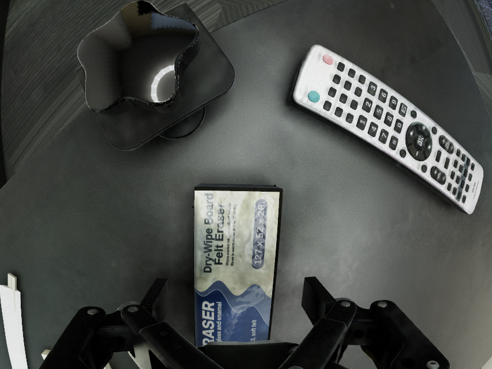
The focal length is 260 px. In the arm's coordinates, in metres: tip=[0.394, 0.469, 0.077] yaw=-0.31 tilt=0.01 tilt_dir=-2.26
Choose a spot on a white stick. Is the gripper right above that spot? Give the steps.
White stick: at (11, 315)
Spot straight below the gripper: (234, 275)
Offset right in the picture ~ -0.222 m
Offset up in the picture ~ -0.065 m
Picture right, in the arm's axes = (cos(yaw), sin(yaw)) = (cos(-0.31), sin(-0.31)) = (0.952, -0.305)
Picture up, in the arm's axes = (-sin(yaw), cos(yaw)) = (0.305, 0.952)
Move = offset right * picture right + offset up * picture up = -0.222 * (0.952, -0.305) + (-0.065) * (0.305, 0.952) = (-0.231, 0.006) m
New position = tip + move = (0.394, 0.469) + (-0.231, 0.006) = (0.163, 0.475) m
Length of the move = sqrt((-0.231)**2 + 0.006**2) = 0.231 m
Lined up (within 0.02 m)? 0.231 >= 0.02, so no
